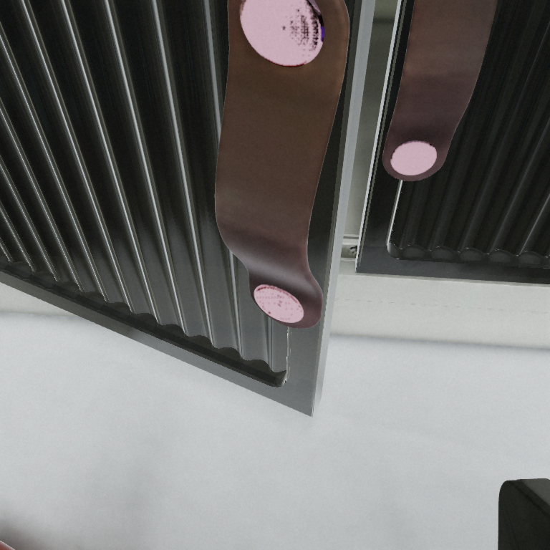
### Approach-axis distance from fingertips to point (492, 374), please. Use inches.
6.1

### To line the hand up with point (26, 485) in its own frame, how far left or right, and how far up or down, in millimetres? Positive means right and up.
(-93, -50)

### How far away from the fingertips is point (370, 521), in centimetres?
13.7

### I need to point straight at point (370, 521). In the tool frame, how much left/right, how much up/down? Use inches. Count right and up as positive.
(1.7, -2.4)

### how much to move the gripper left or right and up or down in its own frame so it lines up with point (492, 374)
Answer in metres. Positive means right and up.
(0.106, -0.012)

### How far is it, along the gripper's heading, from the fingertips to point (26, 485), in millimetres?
125

